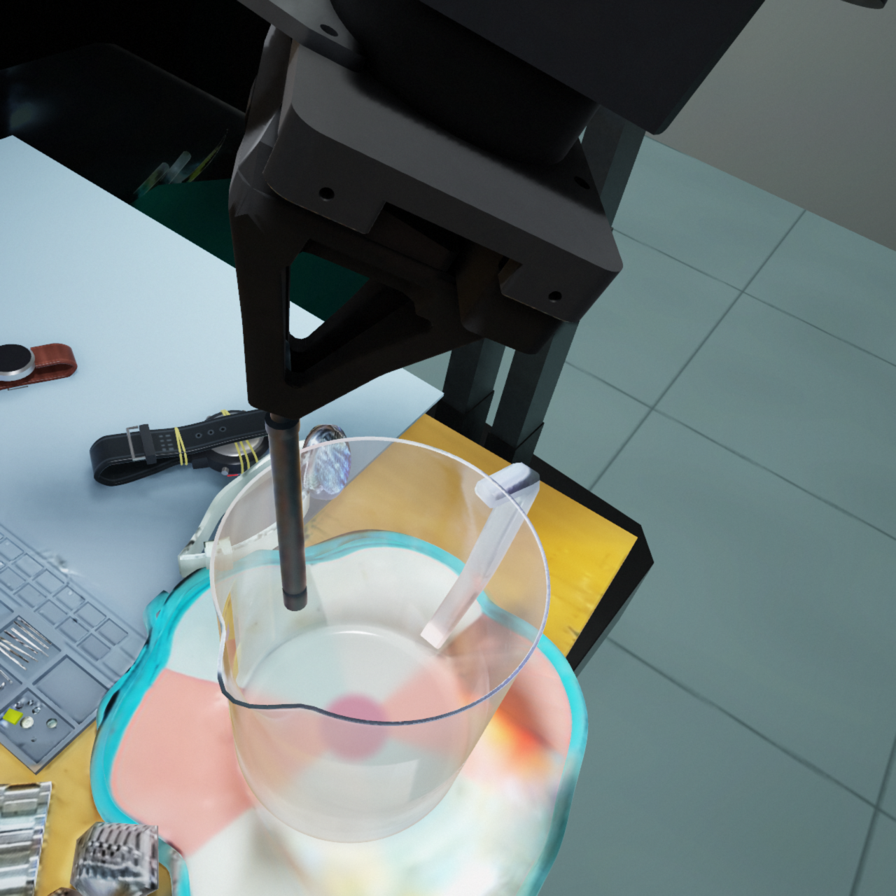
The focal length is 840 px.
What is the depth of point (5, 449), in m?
0.485
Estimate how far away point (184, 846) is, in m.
0.358
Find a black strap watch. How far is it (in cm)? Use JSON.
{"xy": [220, 435], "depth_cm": 49.3}
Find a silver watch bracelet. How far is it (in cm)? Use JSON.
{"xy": [101, 866], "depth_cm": 33.7}
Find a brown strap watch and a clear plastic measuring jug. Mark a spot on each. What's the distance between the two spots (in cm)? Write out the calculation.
Brown strap watch: at (14, 365), depth ~ 50.7 cm
Clear plastic measuring jug: at (402, 544), depth ~ 39.0 cm
Gap in the image plane ~ 25.7 cm
Depth gap = 50.7 - 39.0 = 11.7 cm
Straight-line distance = sqrt(gap in the image plane**2 + depth gap**2) = sqrt(25.7**2 + 11.7**2) = 28.2 cm
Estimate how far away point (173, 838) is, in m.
0.360
